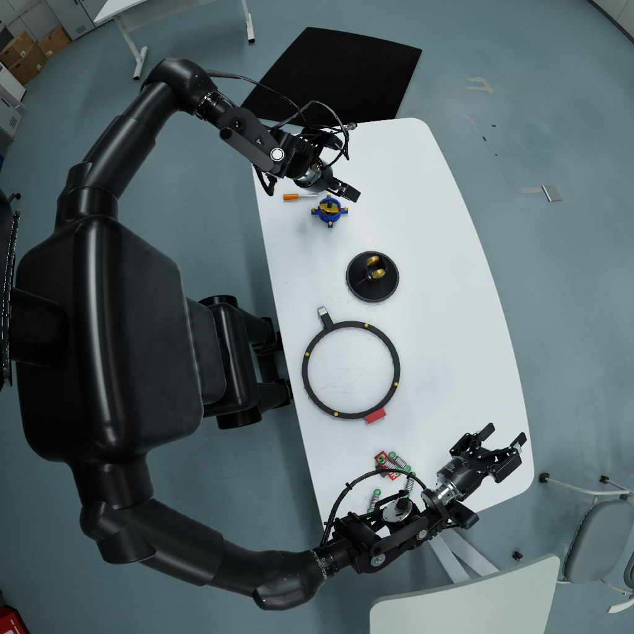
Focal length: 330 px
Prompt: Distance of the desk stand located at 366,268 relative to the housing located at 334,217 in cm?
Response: 17

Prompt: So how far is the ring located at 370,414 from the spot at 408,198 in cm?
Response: 58

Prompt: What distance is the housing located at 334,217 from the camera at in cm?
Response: 81

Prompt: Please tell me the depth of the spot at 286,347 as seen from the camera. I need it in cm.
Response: 78

